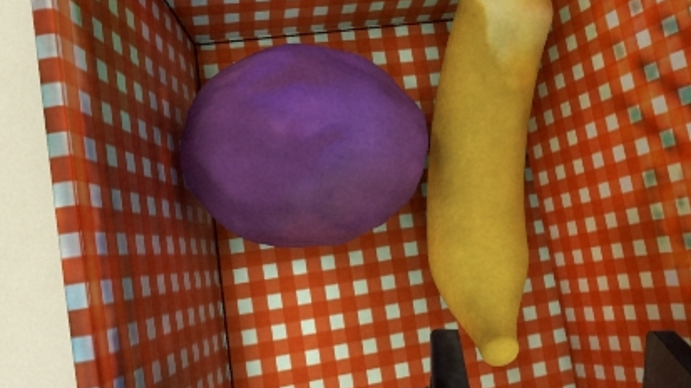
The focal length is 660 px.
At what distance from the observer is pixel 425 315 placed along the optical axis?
9.68 inches

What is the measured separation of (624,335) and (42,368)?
0.198 meters

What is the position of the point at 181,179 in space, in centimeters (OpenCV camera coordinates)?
(-5.1, -0.5, 21.0)

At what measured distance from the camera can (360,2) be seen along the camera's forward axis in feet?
0.783

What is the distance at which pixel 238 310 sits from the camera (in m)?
0.235

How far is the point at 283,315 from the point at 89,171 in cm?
10.8

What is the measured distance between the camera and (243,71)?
0.198 meters

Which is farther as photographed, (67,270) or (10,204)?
(10,204)

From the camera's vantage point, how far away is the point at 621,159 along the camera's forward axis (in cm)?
21.5

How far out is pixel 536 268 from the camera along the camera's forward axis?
25.5 cm

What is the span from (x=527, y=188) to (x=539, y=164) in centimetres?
1.1

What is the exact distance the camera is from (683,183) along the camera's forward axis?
0.635 ft

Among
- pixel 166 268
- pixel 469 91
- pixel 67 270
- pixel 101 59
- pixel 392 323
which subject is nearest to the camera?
pixel 67 270

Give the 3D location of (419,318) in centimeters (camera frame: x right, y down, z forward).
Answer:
(2.8, 4.7, 24.5)

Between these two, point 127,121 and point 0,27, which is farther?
point 0,27

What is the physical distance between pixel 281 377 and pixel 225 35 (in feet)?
0.411

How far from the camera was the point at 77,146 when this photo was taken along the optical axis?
14.4cm
